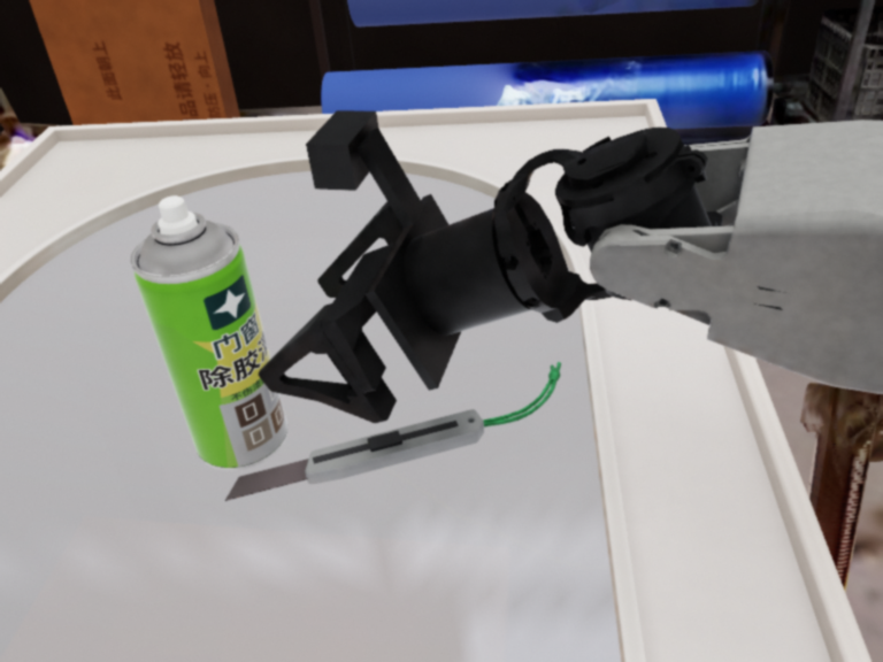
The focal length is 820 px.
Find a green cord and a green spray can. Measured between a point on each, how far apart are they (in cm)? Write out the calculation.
Green cord: at (489, 422), depth ≈ 56.3 cm
Green spray can: at (223, 417), depth ≈ 52.4 cm
Difference across the image ≈ 17.3 cm
Depth difference = 56.3 - 52.4 = 3.9 cm
Total distance = sqrt(difference across the image^2 + depth difference^2) = sqrt(17.3^2 + 3.9^2) = 17.7 cm
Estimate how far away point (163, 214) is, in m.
0.465
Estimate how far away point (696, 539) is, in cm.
47.6
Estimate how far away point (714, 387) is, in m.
0.579
